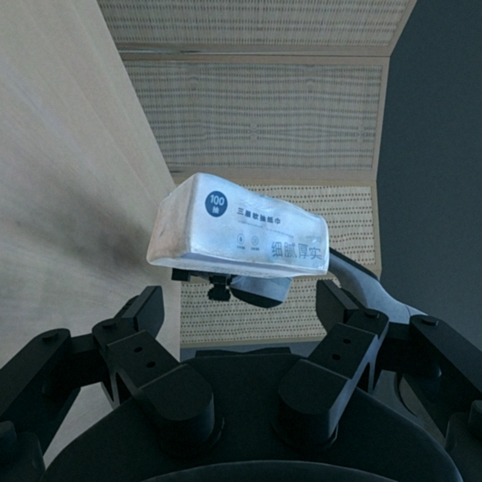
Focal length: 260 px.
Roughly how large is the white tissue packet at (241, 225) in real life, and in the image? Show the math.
Real size ≈ 16.5 cm
Edge pixels: (157, 217), (328, 235)
Apparent size = √((328 − 157)² + (235 − 217)²) = 172 px
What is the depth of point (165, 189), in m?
0.794
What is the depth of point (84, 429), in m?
0.326
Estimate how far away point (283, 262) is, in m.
0.224
